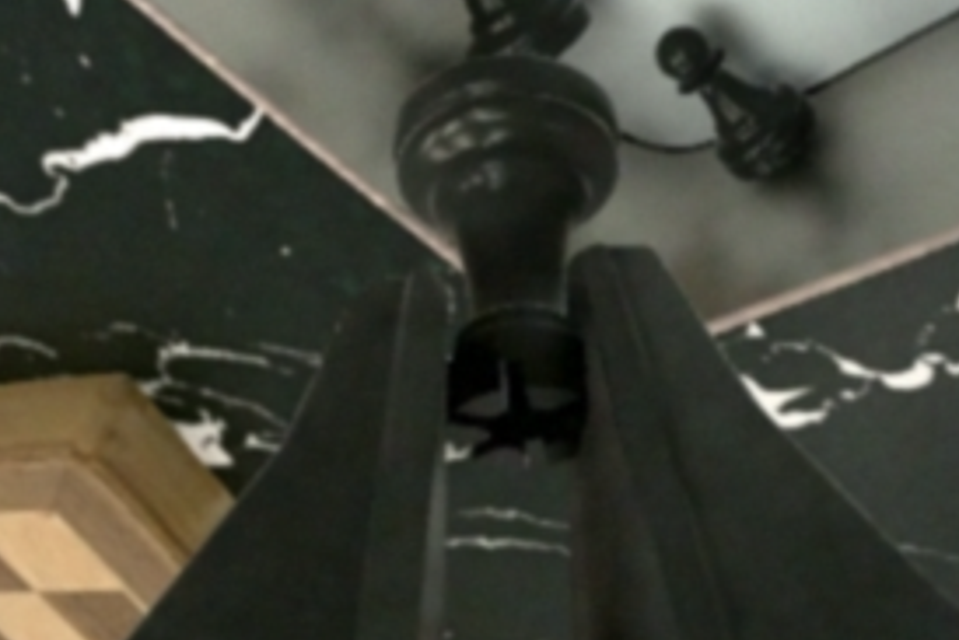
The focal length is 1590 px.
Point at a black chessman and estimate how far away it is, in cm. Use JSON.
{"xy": [470, 148], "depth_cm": 11.8}
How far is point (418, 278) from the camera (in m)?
0.11
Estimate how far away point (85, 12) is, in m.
0.29
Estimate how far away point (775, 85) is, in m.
0.24
